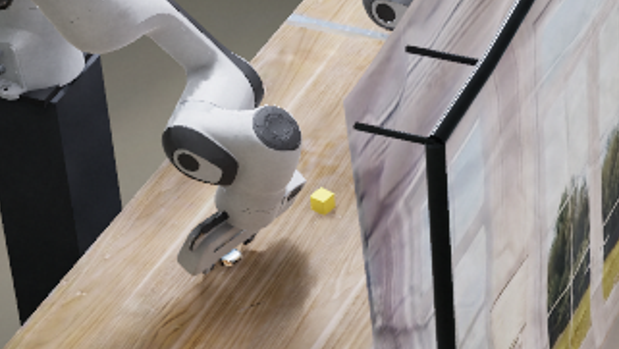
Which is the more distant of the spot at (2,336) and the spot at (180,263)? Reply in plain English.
I'd go with the spot at (2,336).

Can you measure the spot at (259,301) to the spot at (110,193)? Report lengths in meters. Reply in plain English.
The distance is about 0.72 m.

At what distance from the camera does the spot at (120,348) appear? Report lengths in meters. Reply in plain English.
3.48 m, roughly.

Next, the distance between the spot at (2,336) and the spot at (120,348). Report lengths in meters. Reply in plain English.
Roughly 1.45 m in a straight line.

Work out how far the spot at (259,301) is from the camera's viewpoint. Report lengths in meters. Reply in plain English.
Estimated at 3.54 m.

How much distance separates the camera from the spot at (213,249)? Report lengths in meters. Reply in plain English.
Around 3.48 m.

